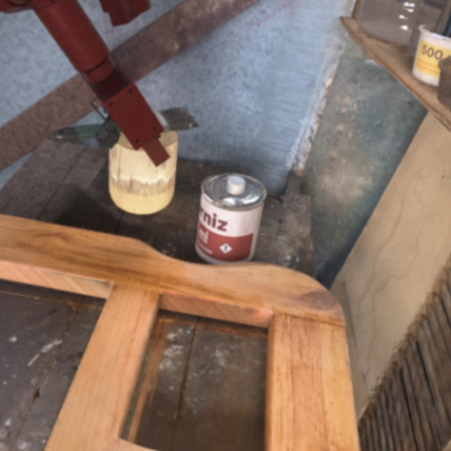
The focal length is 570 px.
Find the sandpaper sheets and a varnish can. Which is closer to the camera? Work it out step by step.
Sandpaper sheets: at (445, 16), depth ~ 76.4 cm
Varnish can: at (225, 226), depth ~ 94.5 cm
Depths: 76.4 < 94.5
Closer: sandpaper sheets
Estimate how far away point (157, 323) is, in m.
0.866
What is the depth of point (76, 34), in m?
0.627
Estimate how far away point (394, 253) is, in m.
1.183
